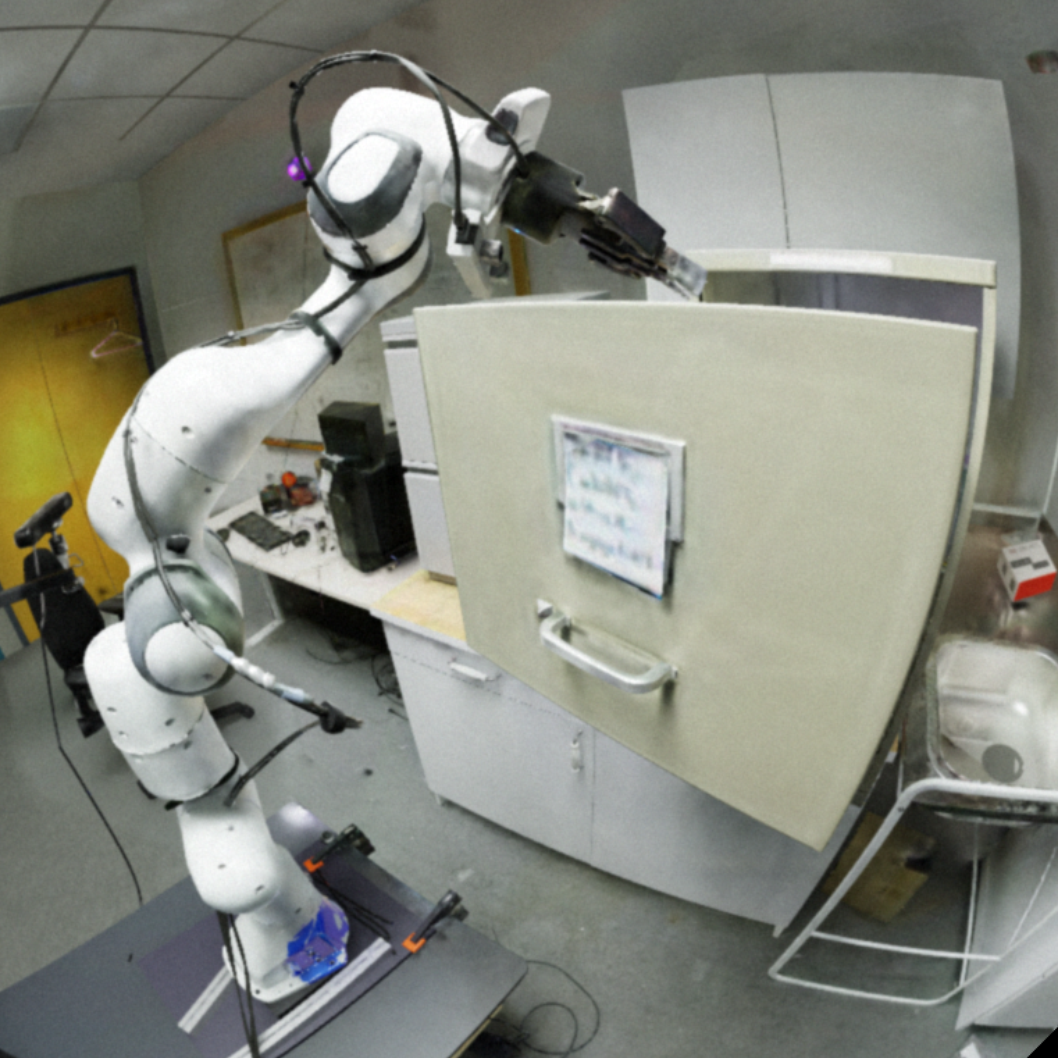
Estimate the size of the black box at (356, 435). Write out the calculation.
Physical span ≈ 22.2 cm
Edges: (322, 442), (384, 431)
Span in pixels = √((384 − 322)² + (442 − 431)²) = 63 px
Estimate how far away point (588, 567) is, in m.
0.34
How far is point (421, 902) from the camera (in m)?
0.75
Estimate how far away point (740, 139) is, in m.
1.07
